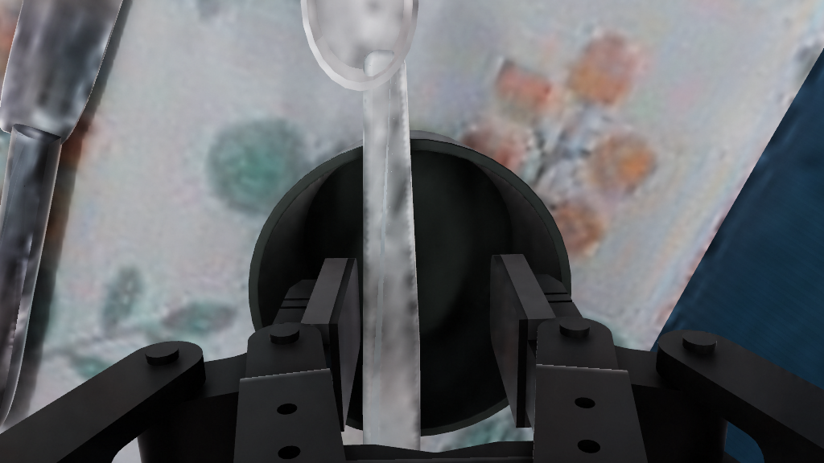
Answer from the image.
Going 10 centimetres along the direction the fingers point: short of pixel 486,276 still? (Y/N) N
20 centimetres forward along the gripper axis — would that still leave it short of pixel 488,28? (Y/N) N
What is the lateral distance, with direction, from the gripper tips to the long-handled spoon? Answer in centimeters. left 1.4 centimetres
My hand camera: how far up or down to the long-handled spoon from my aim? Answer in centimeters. up 5.7 centimetres
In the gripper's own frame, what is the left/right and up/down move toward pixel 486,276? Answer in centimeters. right 2.0 centimetres, down 1.4 centimetres
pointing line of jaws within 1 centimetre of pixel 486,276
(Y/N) N
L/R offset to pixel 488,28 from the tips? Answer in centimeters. right 1.9 centimetres
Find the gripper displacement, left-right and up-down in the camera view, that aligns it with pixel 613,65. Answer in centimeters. right 5.6 centimetres, up 4.7 centimetres
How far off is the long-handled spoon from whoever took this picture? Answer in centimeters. 14.8 centimetres
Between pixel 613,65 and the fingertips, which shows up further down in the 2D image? the fingertips
